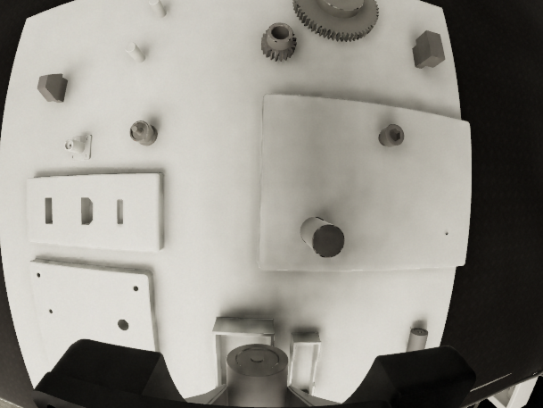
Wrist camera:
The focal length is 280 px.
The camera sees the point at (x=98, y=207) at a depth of 164mm.
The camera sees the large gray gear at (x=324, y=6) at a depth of 159mm.
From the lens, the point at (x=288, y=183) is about 164mm away.
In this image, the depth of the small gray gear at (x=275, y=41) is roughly 154mm.
